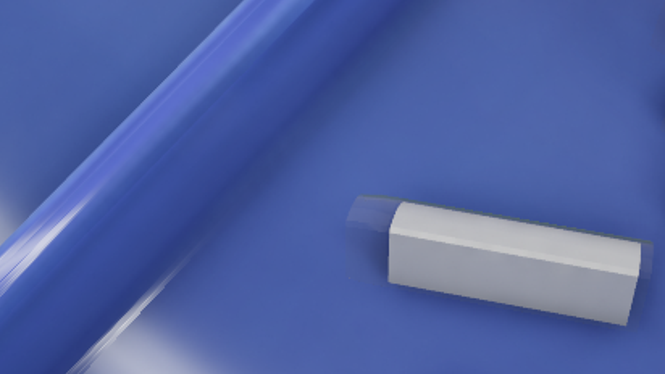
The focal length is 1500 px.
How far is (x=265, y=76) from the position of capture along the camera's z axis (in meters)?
0.341

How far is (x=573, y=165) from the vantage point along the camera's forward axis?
1.133 feet

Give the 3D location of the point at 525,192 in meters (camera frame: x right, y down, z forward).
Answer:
(0.044, 0.001, 0.343)

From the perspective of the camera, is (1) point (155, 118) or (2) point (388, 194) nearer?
(1) point (155, 118)

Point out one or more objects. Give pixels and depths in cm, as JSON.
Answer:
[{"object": "white elongated block", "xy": [541, 260], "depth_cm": 31.5}]

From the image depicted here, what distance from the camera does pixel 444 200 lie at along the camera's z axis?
13.54 inches

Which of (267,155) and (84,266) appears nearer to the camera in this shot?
(84,266)

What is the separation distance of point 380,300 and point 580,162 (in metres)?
0.057

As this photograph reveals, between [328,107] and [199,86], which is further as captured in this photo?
[328,107]

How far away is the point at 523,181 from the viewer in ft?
1.131

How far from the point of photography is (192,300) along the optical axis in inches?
13.32

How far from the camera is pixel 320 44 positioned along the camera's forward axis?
0.349 metres

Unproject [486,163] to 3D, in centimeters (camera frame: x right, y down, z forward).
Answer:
(3.6, -0.5, 34.7)

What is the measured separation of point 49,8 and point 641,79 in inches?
5.75

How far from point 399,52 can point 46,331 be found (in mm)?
107

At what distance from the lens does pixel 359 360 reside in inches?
12.97

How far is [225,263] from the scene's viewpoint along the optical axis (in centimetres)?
34.1

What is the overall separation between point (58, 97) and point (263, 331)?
0.262 ft
